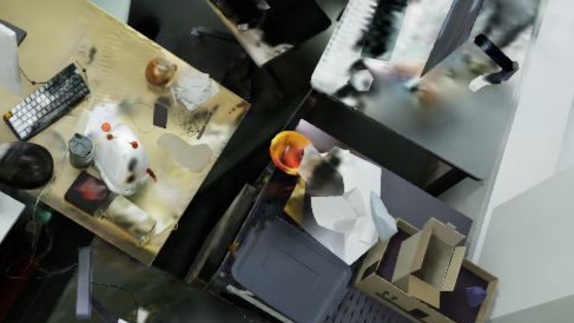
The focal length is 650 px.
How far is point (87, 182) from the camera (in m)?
2.212
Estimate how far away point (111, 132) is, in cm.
216.2
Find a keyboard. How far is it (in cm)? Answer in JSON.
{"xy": [68, 87], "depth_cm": 234.0}
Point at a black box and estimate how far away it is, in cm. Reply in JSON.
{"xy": [84, 190], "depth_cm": 219.8}
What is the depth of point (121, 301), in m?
2.174
